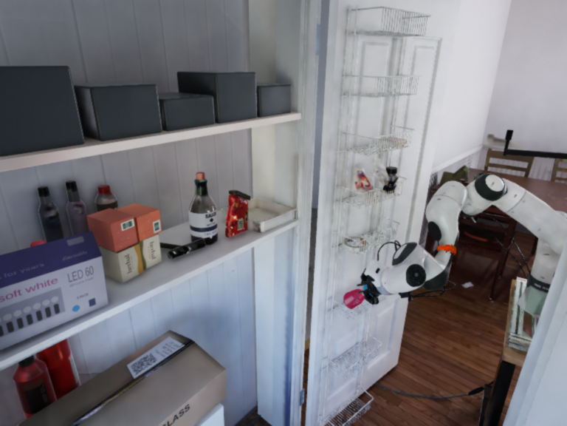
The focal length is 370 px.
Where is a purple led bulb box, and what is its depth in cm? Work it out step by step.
Location: (26, 300)
Edge pixels: (35, 245), (57, 326)
Apparent size = √((57 − 35)² + (326 − 245)²) = 84 px
Actual size ≈ 18.4 cm
Depth = focal length × actual size / apparent size = 370 × 18.4 / 84 = 81.0 cm
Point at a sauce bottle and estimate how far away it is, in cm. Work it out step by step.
Location: (208, 225)
Edge pixels: (200, 171), (204, 240)
Apparent size = √((204 − 200)² + (240 − 171)²) = 69 px
Actual size ≈ 21.4 cm
Depth = focal length × actual size / apparent size = 370 × 21.4 / 69 = 114.8 cm
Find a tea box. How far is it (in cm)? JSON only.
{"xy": [122, 271], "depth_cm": 96.4}
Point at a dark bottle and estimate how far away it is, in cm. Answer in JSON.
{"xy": [47, 211], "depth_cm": 95.1}
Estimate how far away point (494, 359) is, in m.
2.396
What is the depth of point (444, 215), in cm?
129.3
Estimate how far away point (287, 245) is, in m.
1.438
